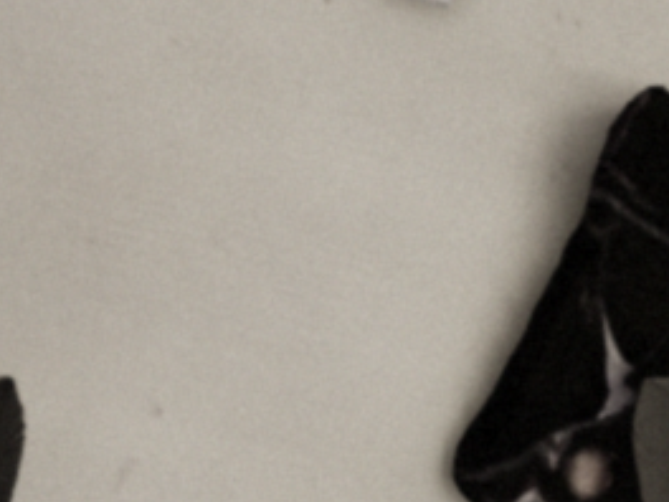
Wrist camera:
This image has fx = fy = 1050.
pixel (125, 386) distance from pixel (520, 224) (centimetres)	15.4
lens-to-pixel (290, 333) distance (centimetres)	36.4
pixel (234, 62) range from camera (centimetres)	37.1
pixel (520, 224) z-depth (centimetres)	38.8
